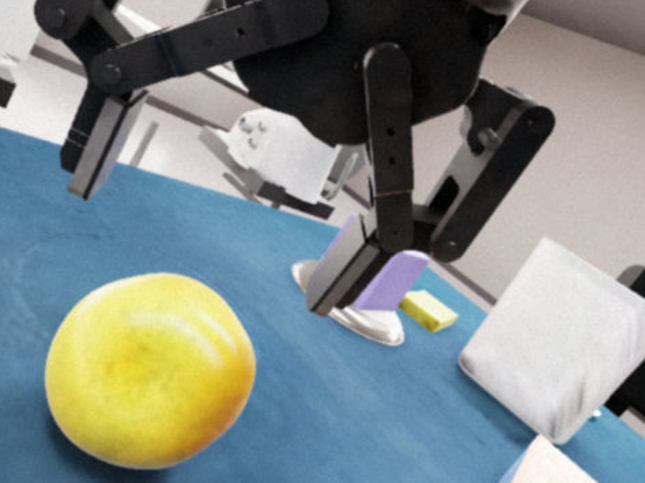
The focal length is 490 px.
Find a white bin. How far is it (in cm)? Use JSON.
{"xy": [530, 368], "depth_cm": 49.0}
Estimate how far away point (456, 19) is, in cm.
13.3
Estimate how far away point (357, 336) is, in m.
0.449
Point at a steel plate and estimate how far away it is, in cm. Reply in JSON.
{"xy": [389, 331], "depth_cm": 47.8}
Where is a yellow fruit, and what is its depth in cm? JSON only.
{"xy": [193, 372], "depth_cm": 16.6}
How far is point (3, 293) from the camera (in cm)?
24.2
